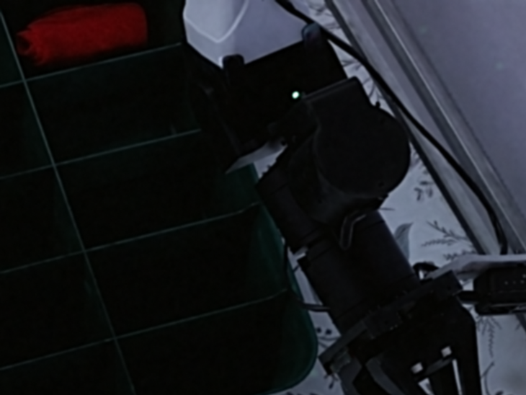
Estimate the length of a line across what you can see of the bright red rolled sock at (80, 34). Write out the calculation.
True size ~ 8.6 cm
Opposite edges: (15, 43), (146, 27)
Apparent size = sqrt((146 - 15)**2 + (43 - 27)**2) = 132 px
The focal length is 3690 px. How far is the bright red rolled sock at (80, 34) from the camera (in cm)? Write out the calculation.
Depth = focal length * true size / apparent size = 3690 * 8.6 / 132 = 240.4 cm
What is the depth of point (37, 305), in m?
2.338
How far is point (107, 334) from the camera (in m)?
2.284
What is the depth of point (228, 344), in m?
2.364
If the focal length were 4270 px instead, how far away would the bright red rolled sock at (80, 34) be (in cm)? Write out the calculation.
Depth = focal length * true size / apparent size = 4270 * 8.6 / 132 = 278.2 cm
